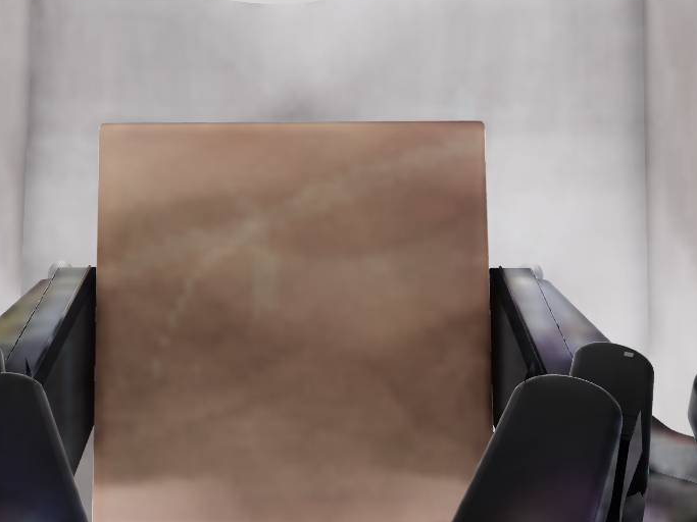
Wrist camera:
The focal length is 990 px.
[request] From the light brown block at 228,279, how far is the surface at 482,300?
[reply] 3.6 cm
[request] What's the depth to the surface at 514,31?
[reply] 23.6 cm
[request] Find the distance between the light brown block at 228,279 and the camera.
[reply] 14.0 cm
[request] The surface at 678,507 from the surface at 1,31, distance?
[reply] 16.9 cm
